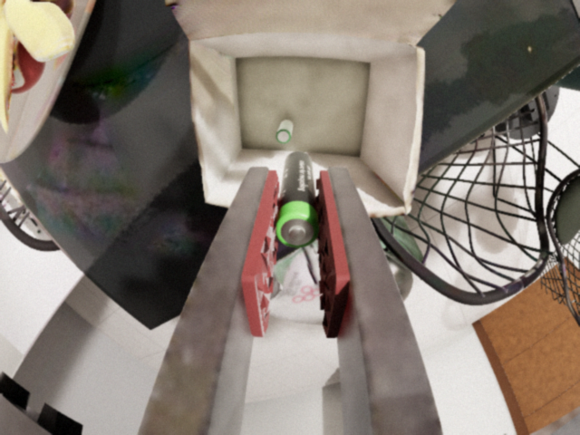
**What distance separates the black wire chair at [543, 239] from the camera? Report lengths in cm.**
29.6

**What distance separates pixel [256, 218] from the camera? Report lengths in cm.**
4.9

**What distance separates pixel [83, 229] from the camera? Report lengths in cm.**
28.1

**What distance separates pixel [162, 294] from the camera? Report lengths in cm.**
32.9

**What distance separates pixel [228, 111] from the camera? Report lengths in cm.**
17.3

